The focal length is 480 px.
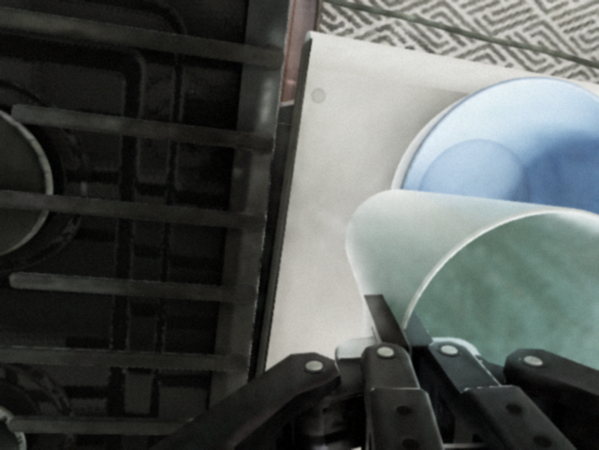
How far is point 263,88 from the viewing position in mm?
298

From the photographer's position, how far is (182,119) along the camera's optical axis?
325 millimetres

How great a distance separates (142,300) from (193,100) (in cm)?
15.0

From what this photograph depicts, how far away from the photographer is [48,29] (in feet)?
0.890

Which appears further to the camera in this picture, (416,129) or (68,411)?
(68,411)

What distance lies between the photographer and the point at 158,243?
35.0 cm

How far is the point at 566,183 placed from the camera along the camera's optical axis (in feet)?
1.181

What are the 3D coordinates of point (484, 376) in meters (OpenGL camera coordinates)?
(0.042, -0.034, -0.109)

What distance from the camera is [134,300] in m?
0.357

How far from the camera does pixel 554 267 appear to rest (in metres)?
0.191

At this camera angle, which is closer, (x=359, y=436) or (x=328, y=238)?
(x=359, y=436)

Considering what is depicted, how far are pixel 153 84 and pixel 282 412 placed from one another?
10.97 inches

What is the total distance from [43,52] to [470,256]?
0.982ft

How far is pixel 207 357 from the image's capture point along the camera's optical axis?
12.98 inches

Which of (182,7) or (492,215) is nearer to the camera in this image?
(492,215)

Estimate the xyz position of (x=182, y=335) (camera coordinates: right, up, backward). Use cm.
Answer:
(-8.6, -8.2, -35.9)

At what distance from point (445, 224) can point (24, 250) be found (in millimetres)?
317
